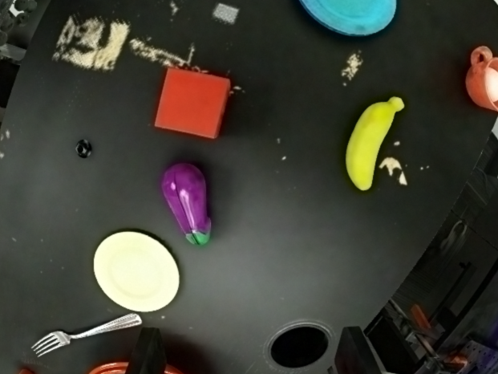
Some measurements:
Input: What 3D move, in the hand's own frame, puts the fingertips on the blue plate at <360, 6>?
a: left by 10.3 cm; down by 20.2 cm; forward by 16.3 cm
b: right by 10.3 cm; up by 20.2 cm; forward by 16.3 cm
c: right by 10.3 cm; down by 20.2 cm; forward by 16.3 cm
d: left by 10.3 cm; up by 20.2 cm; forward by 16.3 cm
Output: b
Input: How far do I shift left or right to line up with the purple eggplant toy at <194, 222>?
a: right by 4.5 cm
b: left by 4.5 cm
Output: b
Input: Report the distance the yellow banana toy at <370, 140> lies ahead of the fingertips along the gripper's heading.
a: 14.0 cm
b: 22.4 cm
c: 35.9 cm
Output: a
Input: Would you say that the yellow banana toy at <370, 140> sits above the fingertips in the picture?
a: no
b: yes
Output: b
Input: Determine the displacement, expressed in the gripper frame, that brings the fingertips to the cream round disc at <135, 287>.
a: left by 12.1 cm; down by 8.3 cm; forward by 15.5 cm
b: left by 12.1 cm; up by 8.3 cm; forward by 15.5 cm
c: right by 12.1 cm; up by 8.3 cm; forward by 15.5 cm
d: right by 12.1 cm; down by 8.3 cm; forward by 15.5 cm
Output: a
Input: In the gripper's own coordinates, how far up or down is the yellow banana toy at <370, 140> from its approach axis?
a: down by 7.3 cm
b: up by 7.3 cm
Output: b
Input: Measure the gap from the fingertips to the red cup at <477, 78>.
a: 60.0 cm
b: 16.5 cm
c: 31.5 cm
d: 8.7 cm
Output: c
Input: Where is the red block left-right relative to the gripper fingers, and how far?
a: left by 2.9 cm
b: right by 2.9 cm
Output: a
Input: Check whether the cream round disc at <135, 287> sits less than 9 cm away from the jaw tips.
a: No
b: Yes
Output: a
